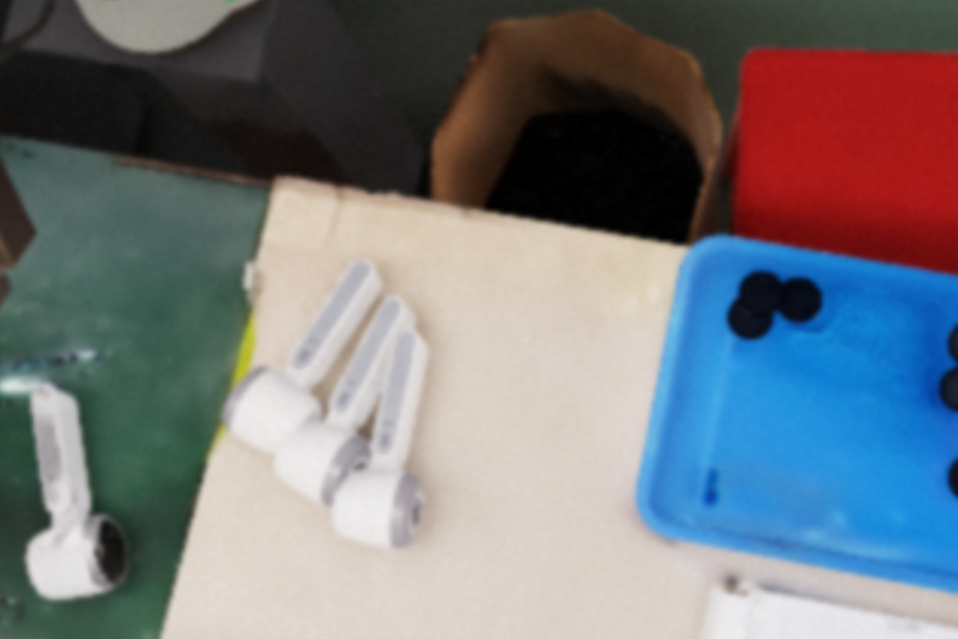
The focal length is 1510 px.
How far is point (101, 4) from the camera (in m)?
1.216
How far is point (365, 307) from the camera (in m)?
1.225
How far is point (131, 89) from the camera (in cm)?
211.0
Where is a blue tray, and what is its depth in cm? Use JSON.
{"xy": [859, 389], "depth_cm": 119.8}
